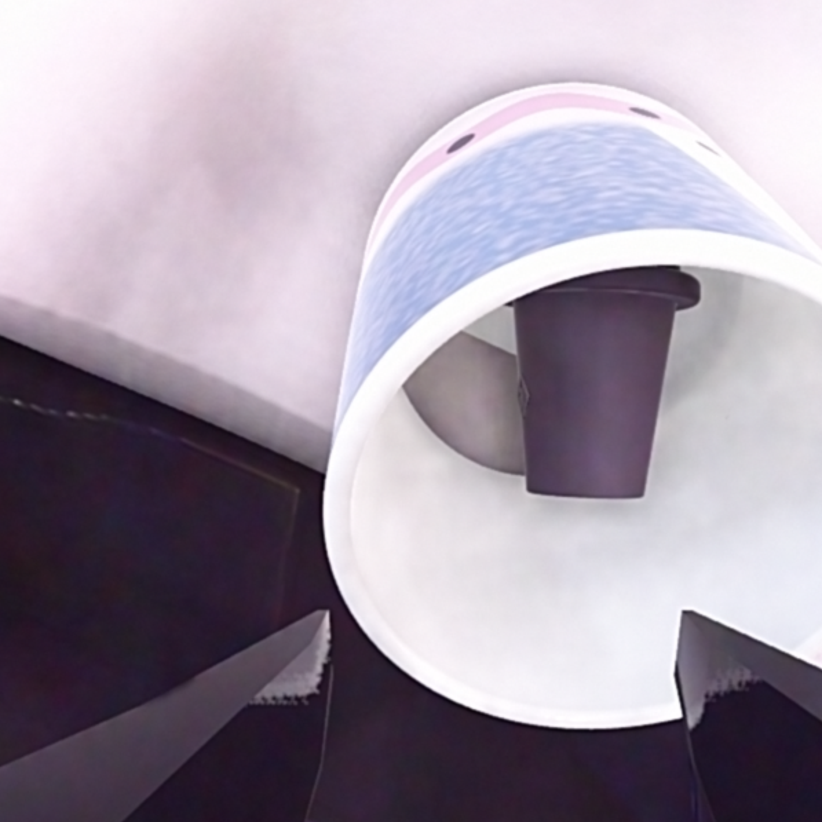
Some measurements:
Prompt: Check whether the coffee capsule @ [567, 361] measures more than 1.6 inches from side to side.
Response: no

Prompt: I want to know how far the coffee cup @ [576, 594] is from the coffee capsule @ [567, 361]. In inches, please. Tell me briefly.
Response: ~1.7 inches

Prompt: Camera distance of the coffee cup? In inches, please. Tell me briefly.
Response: Somewhere near 7.3 inches.

